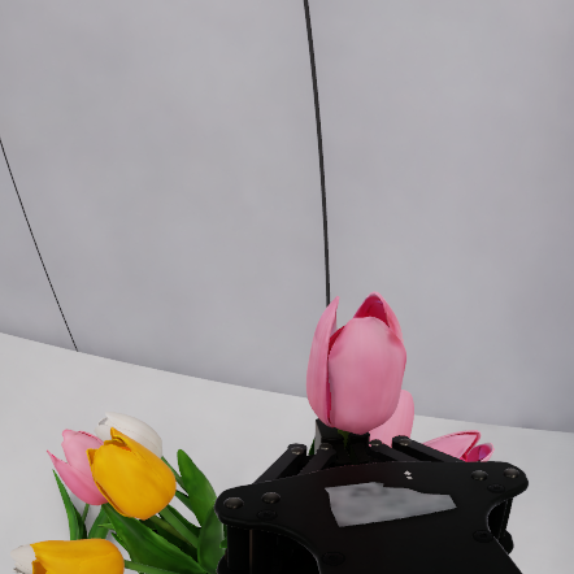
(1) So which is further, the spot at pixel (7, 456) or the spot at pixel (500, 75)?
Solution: the spot at pixel (7, 456)
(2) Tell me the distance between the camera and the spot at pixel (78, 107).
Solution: ~50.8 cm
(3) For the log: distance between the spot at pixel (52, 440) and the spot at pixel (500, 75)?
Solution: ~67.0 cm
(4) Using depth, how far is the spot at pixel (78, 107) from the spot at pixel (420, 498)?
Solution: ~52.9 cm
